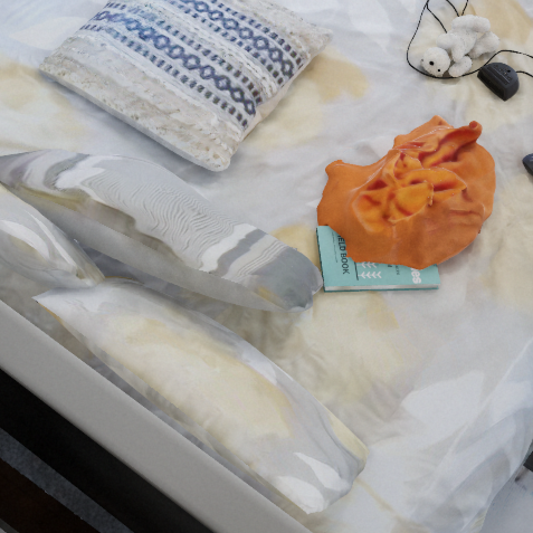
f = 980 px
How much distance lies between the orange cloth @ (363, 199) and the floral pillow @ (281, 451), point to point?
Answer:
approx. 2.2 feet
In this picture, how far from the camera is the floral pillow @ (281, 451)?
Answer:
approx. 5.2 feet
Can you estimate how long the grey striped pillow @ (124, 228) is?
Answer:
approx. 2.0 feet
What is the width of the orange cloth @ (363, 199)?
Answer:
approx. 0.9 feet
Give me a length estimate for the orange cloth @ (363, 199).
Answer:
approx. 1.2 feet
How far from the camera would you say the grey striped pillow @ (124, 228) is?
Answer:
approx. 5.9 feet
